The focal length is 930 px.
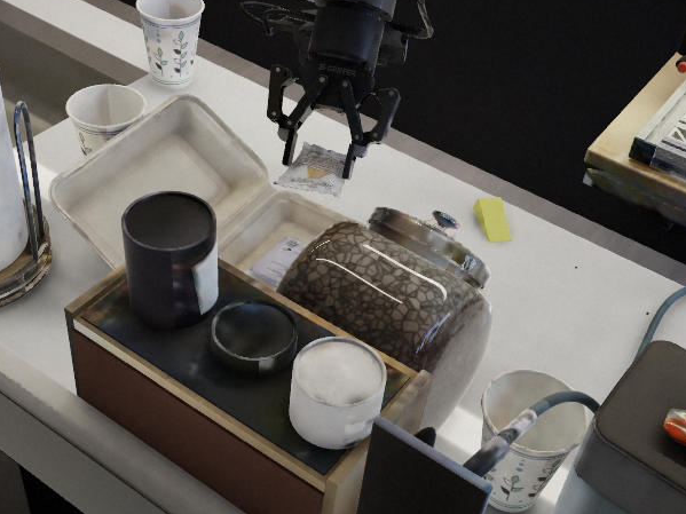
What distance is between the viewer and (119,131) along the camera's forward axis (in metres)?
1.045

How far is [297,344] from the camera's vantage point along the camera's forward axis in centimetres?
70.9

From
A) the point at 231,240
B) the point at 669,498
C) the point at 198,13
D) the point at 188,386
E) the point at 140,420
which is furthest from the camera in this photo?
the point at 198,13

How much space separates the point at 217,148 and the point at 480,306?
0.450 metres

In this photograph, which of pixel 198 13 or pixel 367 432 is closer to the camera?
pixel 367 432

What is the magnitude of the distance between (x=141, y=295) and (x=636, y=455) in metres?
0.370

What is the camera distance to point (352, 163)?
1.000 metres

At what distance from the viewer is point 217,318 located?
0.697 meters

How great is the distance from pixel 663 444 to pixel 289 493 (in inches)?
10.33

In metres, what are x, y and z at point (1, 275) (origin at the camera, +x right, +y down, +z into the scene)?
(-0.353, 0.019, 0.962)

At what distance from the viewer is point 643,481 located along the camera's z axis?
0.634 metres

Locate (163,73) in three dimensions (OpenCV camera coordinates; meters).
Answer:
(-0.248, -0.253, 1.286)

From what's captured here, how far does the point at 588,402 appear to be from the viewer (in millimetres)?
716

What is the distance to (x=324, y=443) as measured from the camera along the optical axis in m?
0.636

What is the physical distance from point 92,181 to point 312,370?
0.485m

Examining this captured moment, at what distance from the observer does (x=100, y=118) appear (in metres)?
1.115

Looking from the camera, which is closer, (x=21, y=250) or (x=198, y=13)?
(x=21, y=250)

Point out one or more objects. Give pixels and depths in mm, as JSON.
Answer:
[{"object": "packet", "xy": [312, 164], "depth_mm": 1007}, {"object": "black holder", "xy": [187, 270], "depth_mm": 671}, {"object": "black round disc", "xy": [243, 326], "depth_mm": 697}, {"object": "paper towel roll", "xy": [15, 218], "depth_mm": 949}, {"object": "paper cup", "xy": [178, 30], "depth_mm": 1235}, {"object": "white cylindrical container", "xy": [344, 418], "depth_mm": 618}]
